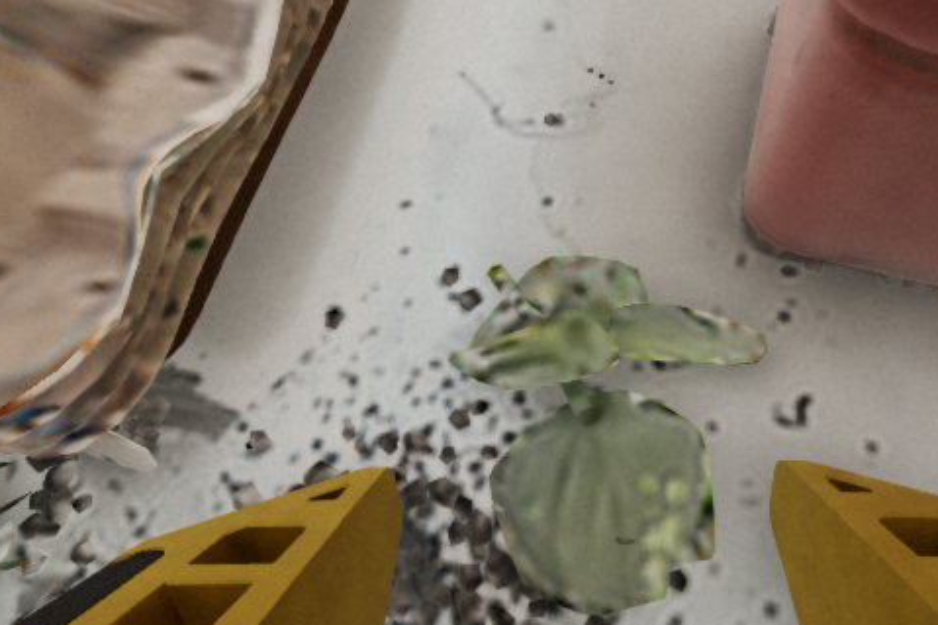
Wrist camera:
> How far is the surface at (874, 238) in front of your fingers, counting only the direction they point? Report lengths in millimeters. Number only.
28
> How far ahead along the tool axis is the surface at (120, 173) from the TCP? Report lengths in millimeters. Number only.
10
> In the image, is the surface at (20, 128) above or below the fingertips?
above
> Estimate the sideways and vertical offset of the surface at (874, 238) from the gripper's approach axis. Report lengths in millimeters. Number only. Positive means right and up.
(+57, +37)
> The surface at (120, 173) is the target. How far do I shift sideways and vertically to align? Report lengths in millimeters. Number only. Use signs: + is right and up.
(-75, +53)
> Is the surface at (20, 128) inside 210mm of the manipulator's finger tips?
yes
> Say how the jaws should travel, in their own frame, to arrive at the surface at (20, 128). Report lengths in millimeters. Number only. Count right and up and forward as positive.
(-88, +60, +9)
